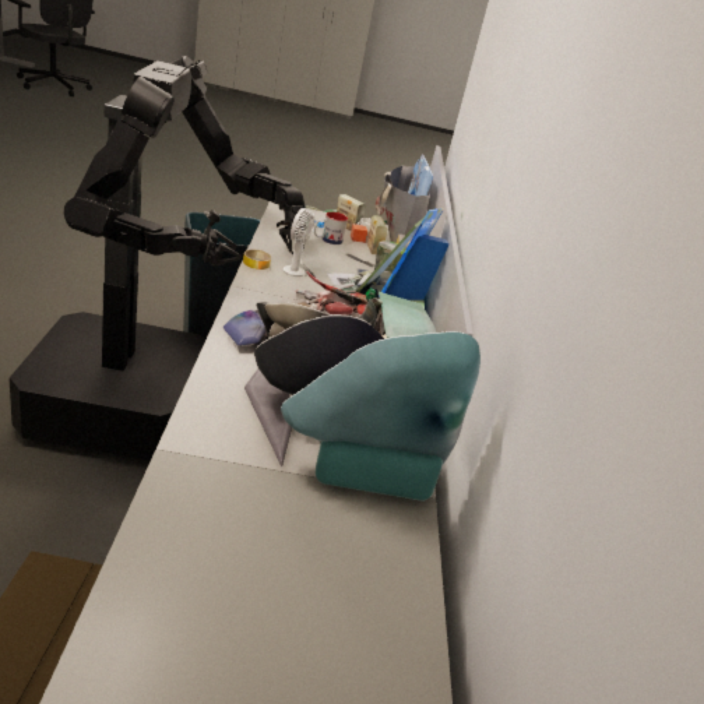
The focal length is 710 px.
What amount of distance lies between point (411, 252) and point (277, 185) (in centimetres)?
58.4

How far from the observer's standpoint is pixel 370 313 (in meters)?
2.05

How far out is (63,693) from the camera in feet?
3.27

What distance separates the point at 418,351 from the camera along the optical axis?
1338 millimetres

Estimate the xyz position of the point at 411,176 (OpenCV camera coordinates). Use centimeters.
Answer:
(23.5, -68.8, 282.5)

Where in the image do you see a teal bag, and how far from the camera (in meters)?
(405, 430), 1.397 meters

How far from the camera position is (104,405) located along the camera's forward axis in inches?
99.33

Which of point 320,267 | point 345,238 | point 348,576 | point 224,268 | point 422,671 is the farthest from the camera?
point 224,268

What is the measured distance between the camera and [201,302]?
121.60 inches

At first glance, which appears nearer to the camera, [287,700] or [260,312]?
[287,700]

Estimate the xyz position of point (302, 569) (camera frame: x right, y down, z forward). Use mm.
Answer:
(-89, 391, 1274)

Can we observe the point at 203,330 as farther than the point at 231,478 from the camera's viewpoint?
Yes

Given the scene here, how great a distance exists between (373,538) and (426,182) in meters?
1.54

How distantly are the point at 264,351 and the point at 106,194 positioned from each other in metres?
0.90

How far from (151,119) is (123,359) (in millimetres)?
968

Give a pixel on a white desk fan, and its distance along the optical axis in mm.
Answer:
(308, 221), 2236 mm

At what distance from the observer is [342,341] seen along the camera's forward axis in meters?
1.53

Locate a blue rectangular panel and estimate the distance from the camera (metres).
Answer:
[421,257], 2.203 metres

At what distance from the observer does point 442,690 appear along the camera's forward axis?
3.641 ft

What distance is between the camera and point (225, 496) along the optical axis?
139.7cm
